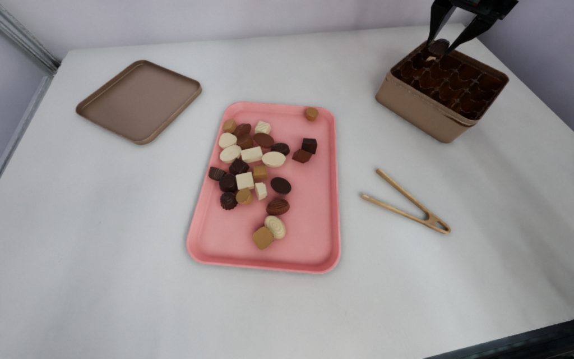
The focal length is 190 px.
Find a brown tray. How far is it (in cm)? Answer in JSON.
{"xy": [136, 96], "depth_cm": 40.3}
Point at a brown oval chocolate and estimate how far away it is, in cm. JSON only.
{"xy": [272, 209], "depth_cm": 28.5}
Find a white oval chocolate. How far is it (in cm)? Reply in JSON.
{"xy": [277, 156], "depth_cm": 33.1}
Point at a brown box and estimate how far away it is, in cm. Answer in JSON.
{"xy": [419, 117], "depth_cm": 37.3}
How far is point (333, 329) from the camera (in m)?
0.24
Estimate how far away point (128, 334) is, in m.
0.23
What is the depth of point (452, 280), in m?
0.27
